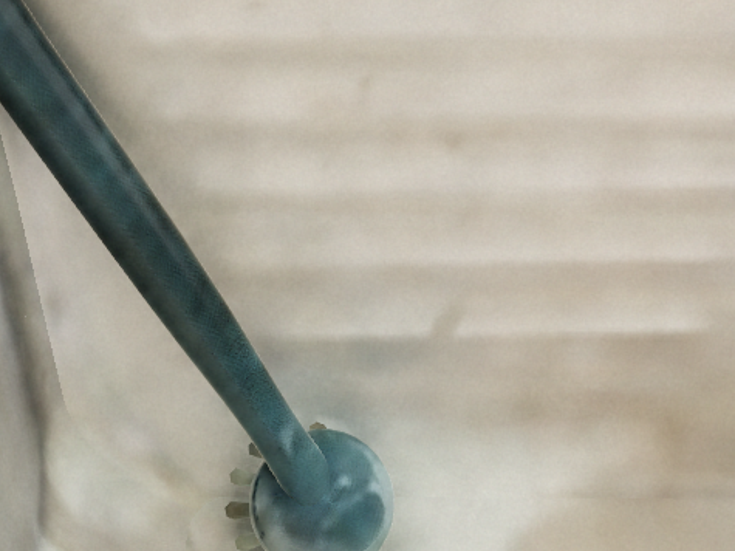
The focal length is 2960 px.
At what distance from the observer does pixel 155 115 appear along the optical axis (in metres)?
0.97

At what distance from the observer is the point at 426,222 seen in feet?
3.30

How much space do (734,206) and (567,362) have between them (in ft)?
0.30

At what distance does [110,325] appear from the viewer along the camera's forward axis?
1.04 meters

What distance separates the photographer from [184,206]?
1.00 meters

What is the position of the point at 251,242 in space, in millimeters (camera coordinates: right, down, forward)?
(-40, -11, 1014)

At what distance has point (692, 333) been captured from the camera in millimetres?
1044

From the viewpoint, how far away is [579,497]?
108.8cm

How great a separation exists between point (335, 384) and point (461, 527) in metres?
0.07

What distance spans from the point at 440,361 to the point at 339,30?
15.6cm

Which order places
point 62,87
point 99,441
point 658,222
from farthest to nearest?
1. point 99,441
2. point 658,222
3. point 62,87

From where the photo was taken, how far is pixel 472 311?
1.04 m

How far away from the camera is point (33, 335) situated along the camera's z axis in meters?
1.02

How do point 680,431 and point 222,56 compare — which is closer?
point 222,56

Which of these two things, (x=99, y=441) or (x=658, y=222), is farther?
(x=99, y=441)

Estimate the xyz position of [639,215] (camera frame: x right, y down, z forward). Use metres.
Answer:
(0.092, -0.020, 1.003)
